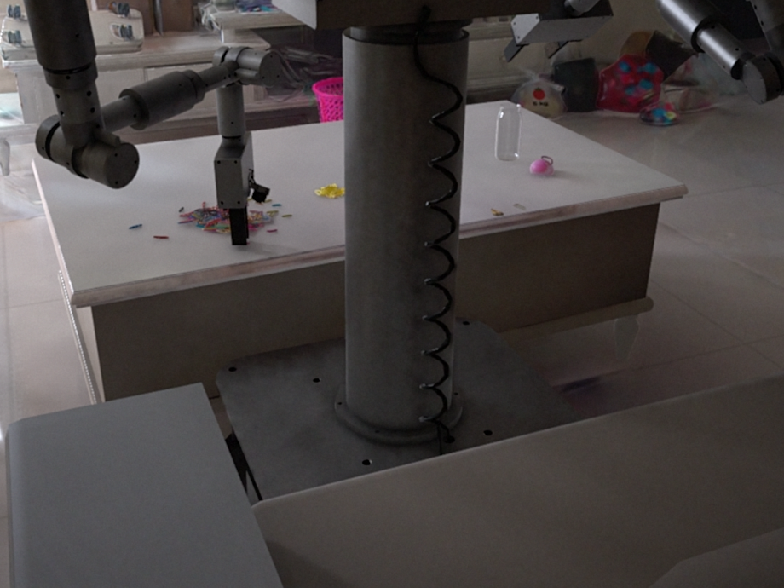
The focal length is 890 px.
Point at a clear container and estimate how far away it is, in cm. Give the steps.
Location: (504, 130)
Edges: (506, 160), (510, 103)
Size in the image = sqrt((510 - 506)^2 + (160 - 103)^2) = 57 px
True size ≈ 12.4 cm
Distance from the camera = focal length * true size / size in the image = 890 * 12.4 / 57 = 193.6 cm
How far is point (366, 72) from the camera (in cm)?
106.4
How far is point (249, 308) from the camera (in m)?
1.550
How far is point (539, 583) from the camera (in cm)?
82.2
